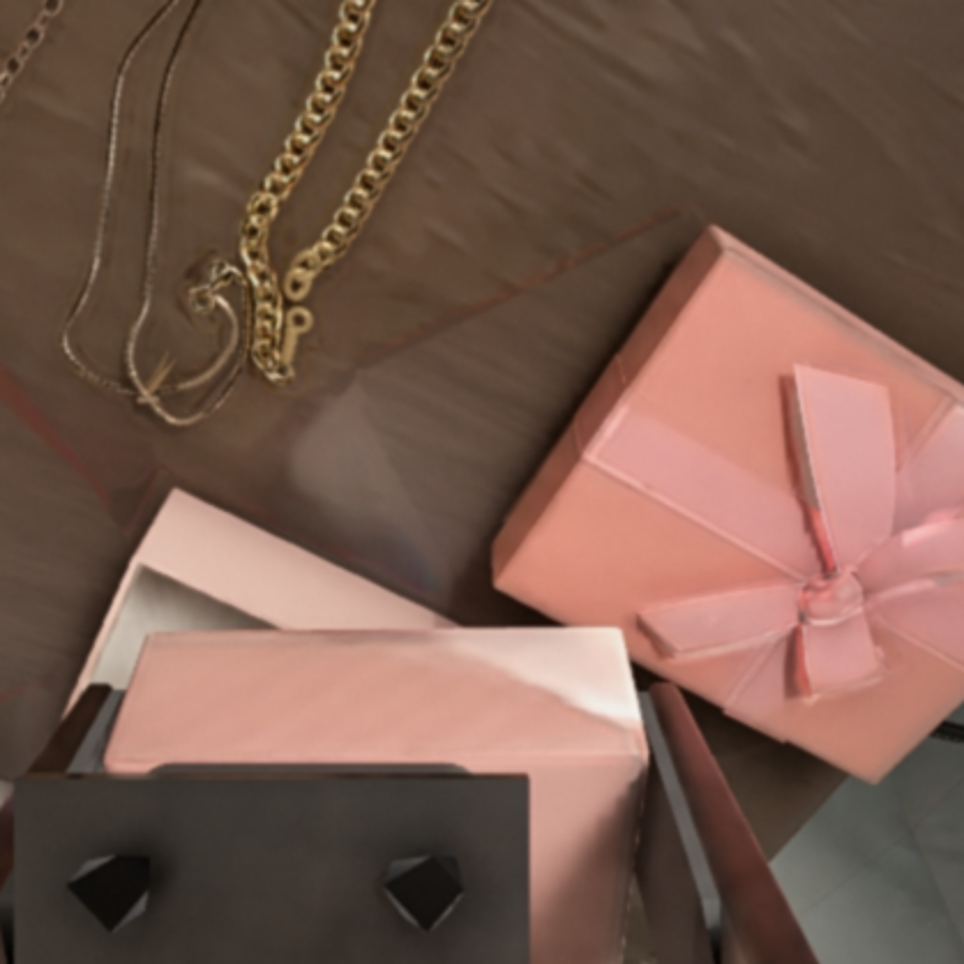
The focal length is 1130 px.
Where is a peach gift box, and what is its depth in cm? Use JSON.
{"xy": [856, 614], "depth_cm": 20.2}
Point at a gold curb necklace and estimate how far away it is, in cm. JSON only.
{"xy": [270, 367], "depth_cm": 21.0}
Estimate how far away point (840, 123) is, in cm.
18.7
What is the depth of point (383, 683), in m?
0.164
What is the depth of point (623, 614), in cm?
20.8
